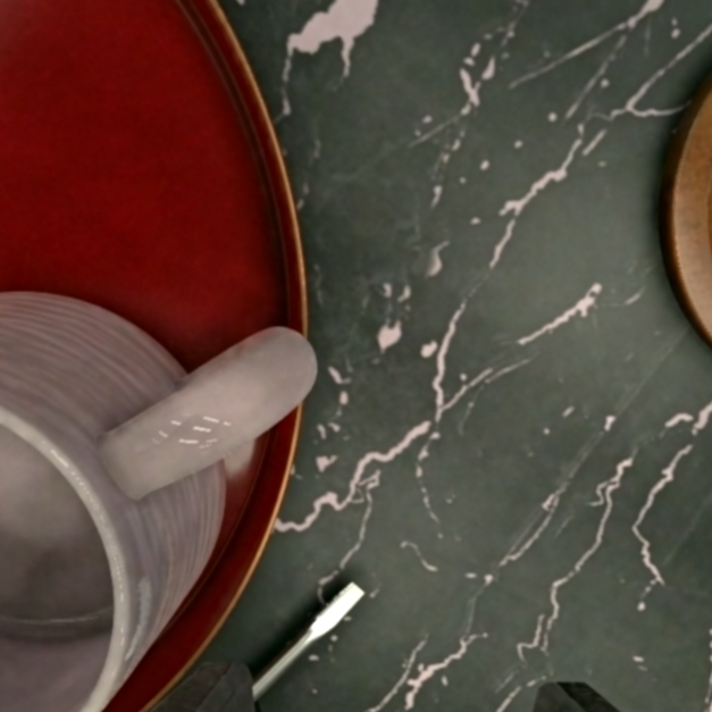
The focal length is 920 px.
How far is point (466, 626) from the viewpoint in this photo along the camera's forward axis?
27.6cm

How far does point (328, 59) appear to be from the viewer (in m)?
0.250

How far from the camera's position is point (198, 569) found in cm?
24.1

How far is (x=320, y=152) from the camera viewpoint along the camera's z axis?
254mm

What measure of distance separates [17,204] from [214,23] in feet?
0.241

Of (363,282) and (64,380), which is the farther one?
(363,282)

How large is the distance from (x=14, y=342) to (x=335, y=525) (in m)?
0.110

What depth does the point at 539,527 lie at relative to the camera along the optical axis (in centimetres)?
27.1

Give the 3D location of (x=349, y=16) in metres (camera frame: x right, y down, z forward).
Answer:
(-0.002, -0.089, 0.248)

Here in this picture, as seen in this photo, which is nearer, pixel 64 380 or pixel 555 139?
pixel 64 380

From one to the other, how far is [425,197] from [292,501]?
3.77 inches

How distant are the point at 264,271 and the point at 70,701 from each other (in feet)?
0.393

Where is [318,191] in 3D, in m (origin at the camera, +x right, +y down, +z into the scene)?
(-0.010, -0.045, 0.256)

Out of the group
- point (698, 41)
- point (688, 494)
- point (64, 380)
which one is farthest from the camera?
point (688, 494)

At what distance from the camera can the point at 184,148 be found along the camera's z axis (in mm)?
250

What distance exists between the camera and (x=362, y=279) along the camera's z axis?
10.21 inches

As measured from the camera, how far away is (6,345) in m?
0.200
